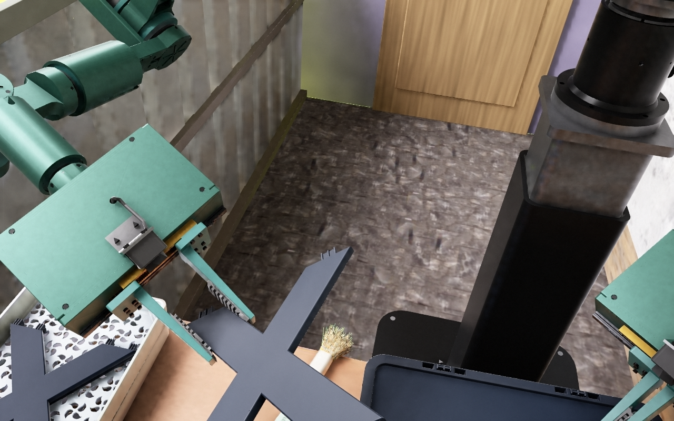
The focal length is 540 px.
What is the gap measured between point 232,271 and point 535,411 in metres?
1.552

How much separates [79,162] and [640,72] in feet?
1.941

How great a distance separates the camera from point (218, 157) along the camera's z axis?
74.39 inches

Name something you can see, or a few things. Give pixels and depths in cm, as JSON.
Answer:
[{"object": "paintbrush", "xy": [333, 343], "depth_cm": 67.2}, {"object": "white tray", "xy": [160, 341], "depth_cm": 65.8}, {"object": "dark x-shaped support", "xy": [19, 404], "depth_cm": 55.1}]

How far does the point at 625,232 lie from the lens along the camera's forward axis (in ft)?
6.322

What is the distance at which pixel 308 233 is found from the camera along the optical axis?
2.087 meters

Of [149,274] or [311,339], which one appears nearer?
[149,274]

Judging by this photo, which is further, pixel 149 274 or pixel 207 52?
pixel 207 52

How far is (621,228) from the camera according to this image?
72.4 cm

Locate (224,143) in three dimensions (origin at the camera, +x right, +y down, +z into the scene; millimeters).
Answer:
(-392, -233, 1876)

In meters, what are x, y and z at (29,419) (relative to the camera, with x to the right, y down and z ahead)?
(-0.307, 0.208, 0.540)

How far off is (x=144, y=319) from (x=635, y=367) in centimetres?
52.6

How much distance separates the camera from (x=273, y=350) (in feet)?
1.204

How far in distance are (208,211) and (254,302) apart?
4.622 feet

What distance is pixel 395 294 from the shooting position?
6.161ft

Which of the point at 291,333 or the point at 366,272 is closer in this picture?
the point at 291,333

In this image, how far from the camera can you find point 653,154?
25.29 inches

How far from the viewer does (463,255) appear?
6.733ft
